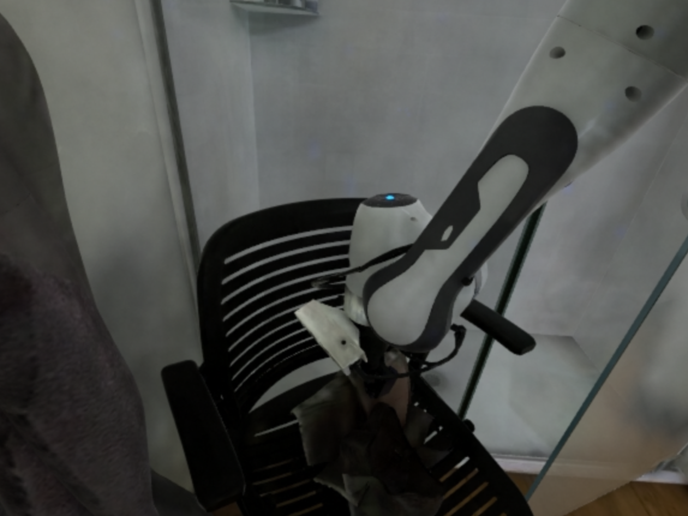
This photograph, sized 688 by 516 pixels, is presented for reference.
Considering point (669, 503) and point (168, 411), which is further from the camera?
point (669, 503)

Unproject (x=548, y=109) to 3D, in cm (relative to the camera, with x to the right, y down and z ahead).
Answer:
(14.8, -10.6, 28.2)

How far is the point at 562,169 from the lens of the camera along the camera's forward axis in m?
0.282

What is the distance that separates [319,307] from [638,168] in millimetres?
1532

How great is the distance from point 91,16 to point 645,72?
612 mm

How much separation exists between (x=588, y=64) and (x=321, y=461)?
617 millimetres

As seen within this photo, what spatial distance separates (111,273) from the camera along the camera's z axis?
0.541 metres

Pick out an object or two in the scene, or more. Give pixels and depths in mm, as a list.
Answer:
- glass shower door [681, 339]: 681 mm
- black chair [225, 436]: 411 mm

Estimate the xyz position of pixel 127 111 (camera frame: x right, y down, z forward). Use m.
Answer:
(-0.339, -0.226, 0.580)

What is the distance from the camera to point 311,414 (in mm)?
560

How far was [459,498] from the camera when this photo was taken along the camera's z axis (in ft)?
1.990

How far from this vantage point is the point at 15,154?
278 millimetres

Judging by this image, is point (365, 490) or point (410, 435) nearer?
point (365, 490)

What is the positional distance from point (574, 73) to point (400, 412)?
20.81 inches

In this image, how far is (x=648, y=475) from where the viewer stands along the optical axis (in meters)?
1.166

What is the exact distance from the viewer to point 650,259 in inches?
56.75

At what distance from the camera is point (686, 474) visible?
117.7 centimetres

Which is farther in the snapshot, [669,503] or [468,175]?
[669,503]
